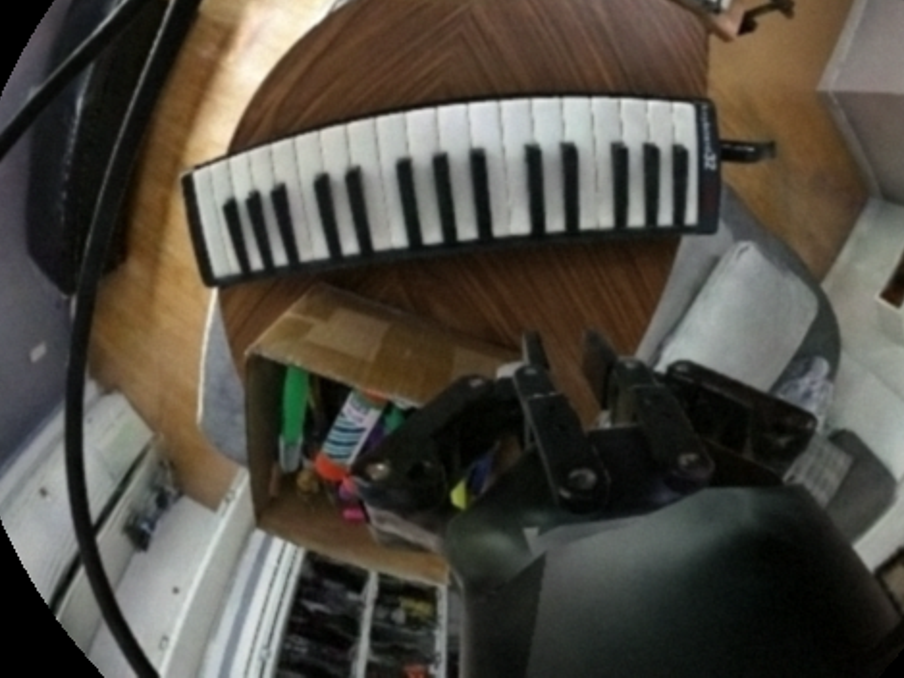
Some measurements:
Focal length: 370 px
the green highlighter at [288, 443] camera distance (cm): 24
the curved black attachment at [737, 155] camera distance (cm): 21
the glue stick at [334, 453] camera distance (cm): 24
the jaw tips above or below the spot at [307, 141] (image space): below
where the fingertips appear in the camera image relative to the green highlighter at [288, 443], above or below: above
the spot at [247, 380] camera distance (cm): 19
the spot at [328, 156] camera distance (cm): 20
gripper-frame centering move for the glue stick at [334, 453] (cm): left: 15, down: 10
